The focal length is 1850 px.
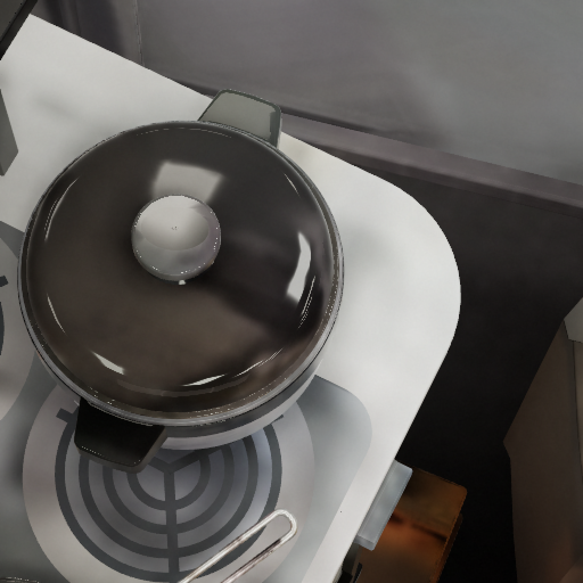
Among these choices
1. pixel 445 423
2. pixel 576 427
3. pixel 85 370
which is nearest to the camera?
pixel 85 370

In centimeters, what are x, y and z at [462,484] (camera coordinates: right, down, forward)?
(15.1, 17.0, 162.9)

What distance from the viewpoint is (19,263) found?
705mm

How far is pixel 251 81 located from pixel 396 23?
0.614 feet

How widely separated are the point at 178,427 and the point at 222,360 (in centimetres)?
3.2

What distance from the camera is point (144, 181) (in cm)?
69.6

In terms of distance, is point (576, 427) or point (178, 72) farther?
point (178, 72)

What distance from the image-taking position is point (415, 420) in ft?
5.406

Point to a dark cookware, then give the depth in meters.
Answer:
(235, 249), 0.686 meters

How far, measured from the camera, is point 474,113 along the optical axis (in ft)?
4.764

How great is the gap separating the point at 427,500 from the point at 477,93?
31.7 cm

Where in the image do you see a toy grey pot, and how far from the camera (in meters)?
(116, 432), 0.684 meters

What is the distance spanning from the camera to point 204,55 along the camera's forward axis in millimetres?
1476

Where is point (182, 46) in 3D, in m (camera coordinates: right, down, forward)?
(-0.087, -0.195, 1.471)

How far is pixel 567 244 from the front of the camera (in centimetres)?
170.9

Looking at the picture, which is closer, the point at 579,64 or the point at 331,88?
the point at 579,64

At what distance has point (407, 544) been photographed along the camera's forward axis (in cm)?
142.4

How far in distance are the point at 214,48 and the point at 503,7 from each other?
0.270 meters

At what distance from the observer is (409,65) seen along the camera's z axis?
55.32 inches
